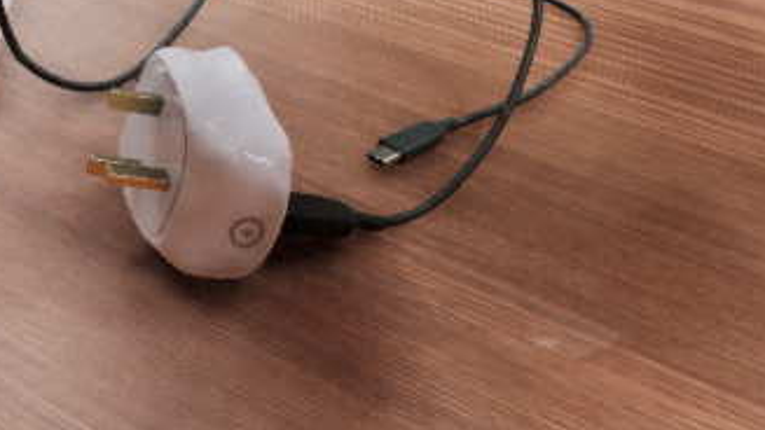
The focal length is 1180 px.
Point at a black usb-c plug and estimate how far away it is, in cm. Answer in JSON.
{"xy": [410, 148], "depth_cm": 39.6}
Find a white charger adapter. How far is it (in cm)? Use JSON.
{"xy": [218, 190], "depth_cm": 31.4}
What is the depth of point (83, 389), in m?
0.295
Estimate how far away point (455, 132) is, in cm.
42.0
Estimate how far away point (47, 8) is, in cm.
49.9
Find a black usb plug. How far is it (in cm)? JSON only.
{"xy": [309, 211], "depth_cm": 34.5}
